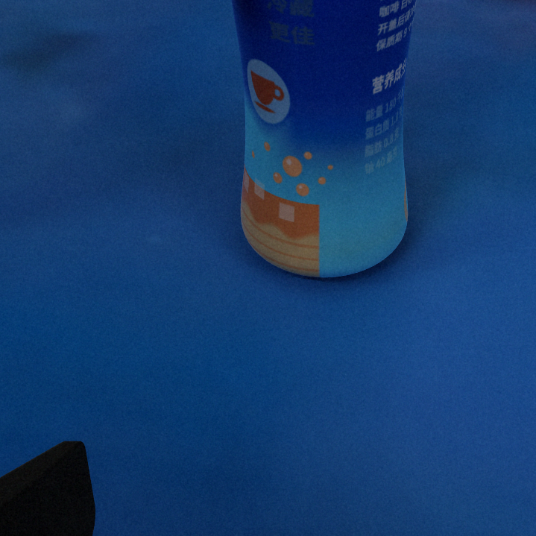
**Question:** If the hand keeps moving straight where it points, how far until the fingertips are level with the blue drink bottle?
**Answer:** 16.7 centimetres.

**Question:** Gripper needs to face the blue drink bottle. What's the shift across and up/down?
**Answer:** 1.4 centimetres to the left and 0.5 centimetres up.

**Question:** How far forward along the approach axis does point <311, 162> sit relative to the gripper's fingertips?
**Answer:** 17.1 centimetres.

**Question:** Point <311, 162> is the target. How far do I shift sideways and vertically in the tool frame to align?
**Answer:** 2.2 centimetres to the left and 1.6 centimetres down.

